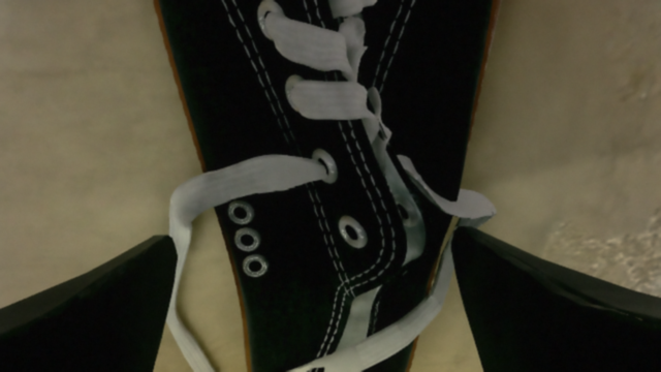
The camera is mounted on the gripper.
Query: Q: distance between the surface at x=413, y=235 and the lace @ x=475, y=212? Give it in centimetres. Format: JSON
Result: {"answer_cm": 2.7}
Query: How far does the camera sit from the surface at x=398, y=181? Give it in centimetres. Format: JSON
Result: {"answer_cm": 11.0}
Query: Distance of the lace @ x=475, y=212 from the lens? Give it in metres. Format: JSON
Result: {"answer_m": 0.134}
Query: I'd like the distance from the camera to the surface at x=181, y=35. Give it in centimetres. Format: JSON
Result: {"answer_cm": 10.9}
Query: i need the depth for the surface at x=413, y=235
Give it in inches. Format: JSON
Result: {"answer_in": 4.6}
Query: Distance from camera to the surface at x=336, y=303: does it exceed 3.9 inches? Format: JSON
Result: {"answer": true}
